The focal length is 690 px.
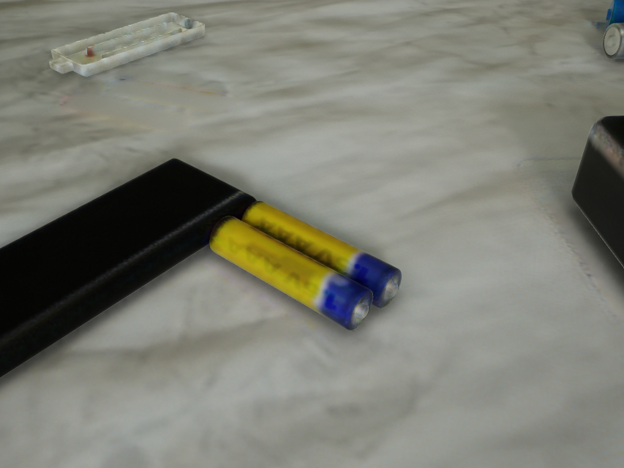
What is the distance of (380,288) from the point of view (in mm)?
155

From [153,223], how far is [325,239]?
44 mm

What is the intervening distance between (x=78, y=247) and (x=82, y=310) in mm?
21

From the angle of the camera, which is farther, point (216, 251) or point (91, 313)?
point (216, 251)

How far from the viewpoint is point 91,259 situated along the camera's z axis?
0.160 metres

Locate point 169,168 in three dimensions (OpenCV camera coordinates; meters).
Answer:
(-0.040, -0.018, 0.193)

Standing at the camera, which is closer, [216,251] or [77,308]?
[77,308]

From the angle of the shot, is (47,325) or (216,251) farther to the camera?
(216,251)

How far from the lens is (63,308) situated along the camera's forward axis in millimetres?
147

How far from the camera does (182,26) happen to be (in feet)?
0.986

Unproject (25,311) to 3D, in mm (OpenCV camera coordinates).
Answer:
(-62, 17, 146)

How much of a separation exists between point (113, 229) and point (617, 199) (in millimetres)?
123

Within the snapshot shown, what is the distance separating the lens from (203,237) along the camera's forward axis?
17.1 centimetres

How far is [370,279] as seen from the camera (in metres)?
0.156

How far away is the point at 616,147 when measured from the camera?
0.169 m

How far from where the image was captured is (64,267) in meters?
0.158
